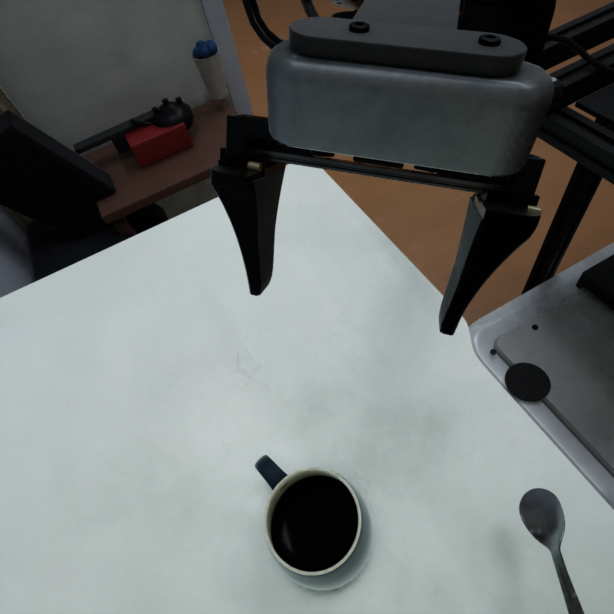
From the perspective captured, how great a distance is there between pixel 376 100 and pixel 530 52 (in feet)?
1.477

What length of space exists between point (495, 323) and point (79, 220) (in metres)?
0.950

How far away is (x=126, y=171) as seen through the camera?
1.088m

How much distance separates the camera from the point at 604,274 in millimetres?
774

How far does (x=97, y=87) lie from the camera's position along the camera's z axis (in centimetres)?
108.5

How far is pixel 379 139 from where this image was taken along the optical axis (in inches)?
5.01

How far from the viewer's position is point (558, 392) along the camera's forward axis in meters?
0.696

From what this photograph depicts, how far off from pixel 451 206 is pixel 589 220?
45.6 centimetres

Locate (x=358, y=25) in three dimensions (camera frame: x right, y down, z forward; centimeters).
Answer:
(1.4, -7.6, 11.8)

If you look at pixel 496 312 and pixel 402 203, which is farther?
pixel 402 203

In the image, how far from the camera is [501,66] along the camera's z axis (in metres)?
0.110

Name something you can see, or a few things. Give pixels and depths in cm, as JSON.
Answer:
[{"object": "teapot", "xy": [161, 119], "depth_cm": 105.3}, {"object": "red box", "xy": [155, 138], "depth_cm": 104.7}, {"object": "dark grey bar", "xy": [120, 128], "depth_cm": 105.9}, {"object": "spoon", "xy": [537, 513], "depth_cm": 29.2}, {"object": "dark blue mug", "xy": [313, 526], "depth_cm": 37.3}, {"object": "black cable", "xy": [587, 56], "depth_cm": 48.9}]

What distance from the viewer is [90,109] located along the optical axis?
3.649 feet

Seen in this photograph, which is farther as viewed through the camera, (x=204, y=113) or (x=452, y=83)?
(x=204, y=113)

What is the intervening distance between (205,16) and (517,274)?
46.03 inches

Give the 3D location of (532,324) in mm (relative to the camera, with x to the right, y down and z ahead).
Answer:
(394, 31, 769)

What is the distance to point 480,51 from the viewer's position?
0.111 meters
